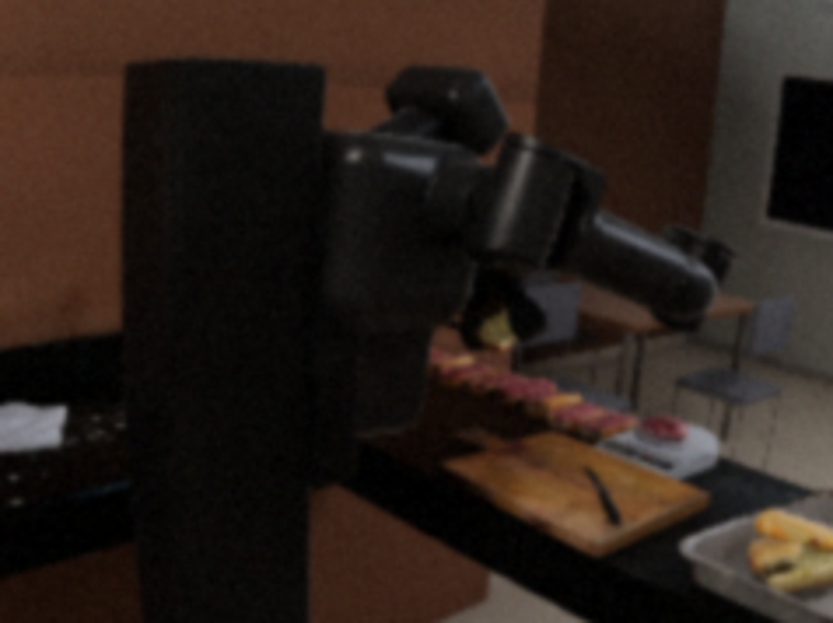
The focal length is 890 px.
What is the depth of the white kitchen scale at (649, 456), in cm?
157.9
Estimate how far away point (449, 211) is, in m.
0.942
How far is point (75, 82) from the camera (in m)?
1.469
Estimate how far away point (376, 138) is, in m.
0.919
